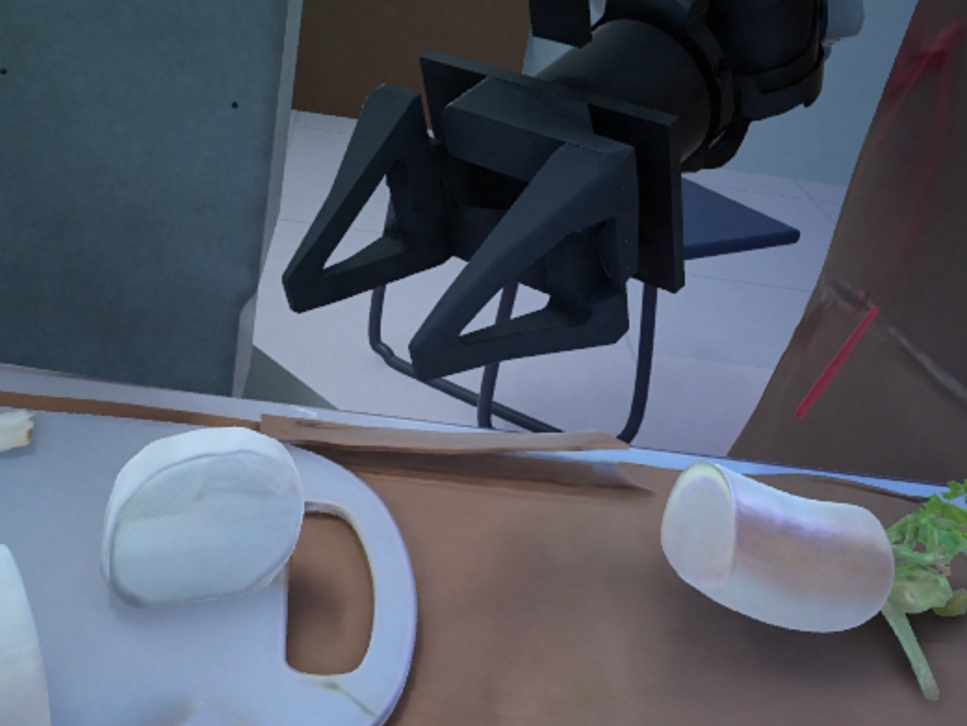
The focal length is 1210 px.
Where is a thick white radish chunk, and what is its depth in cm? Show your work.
Location: (156, 533)
Edge pixels: (104, 528), (304, 501)
Size in the image = sqrt((304 - 104)^2 + (528 - 501)^2) = 202 px
Physical size: about 6.7 cm
Distance from the camera = focal length * physical size / size in the image = 1210 * 6.7 / 202 = 40.1 cm
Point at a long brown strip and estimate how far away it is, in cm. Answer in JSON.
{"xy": [342, 435], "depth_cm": 52.5}
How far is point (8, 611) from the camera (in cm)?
32.2
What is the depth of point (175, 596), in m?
0.408
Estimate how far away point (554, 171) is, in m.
0.356
